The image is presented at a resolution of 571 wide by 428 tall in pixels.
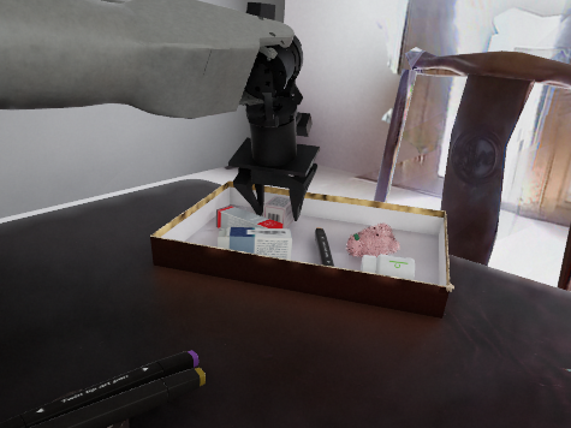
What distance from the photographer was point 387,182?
1.10 m

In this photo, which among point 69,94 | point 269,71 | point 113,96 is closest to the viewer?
point 69,94

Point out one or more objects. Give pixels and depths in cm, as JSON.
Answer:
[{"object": "wooden chair", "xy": [494, 107], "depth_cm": 97.3}, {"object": "black marker", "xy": [93, 422], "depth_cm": 32.2}]

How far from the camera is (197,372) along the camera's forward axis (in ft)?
1.21

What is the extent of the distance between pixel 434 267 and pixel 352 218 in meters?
0.16

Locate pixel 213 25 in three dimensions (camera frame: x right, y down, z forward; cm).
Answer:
(-7.1, -18.5, 51.1)

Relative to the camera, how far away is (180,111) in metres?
0.53

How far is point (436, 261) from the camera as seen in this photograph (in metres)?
0.65

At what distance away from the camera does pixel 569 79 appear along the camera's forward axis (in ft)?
2.95

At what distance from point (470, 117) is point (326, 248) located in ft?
1.76

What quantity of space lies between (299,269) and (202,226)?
0.702 feet

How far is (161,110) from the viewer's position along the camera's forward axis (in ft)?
1.71

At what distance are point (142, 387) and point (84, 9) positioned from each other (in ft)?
1.03

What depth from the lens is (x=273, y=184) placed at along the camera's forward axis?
0.66 metres

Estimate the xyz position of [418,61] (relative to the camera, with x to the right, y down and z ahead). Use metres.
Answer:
(0.270, -0.308, 1.053)

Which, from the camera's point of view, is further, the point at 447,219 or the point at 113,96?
the point at 447,219

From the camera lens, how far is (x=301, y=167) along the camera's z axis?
25.14 inches

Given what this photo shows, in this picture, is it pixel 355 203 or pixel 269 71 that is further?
pixel 355 203
